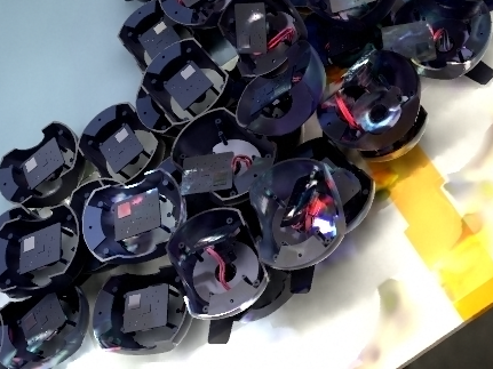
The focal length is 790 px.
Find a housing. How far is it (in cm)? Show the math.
Location: (264, 17)
Opposite edges: (232, 46), (298, 13)
Size in the image = √((298 − 232)² + (46 − 13)²) = 74 px
True size ≈ 7.9 cm
Depth = focal length × true size / size in the image = 790 × 7.9 / 74 = 84.3 cm
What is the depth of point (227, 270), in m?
0.754
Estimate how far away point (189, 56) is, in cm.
85.1
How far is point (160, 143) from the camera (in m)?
0.843
